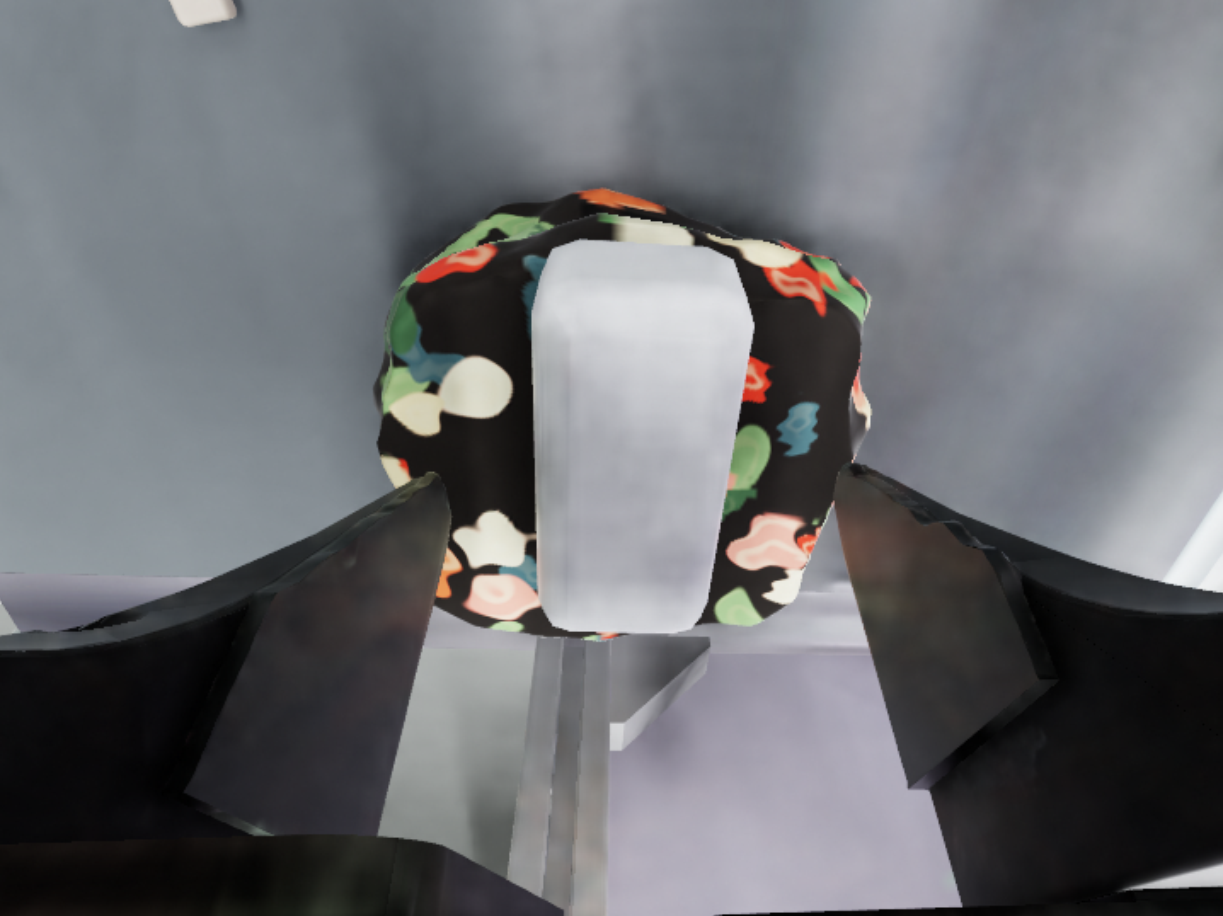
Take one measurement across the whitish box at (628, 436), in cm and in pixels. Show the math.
Physical size ≈ 3.8 cm
Edge pixels: (535, 434), (733, 440)
Size in pixels = √((733 − 535)² + (440 − 434)²) = 198 px
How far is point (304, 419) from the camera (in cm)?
22.6
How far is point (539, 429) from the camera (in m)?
0.14
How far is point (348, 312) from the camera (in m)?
0.21
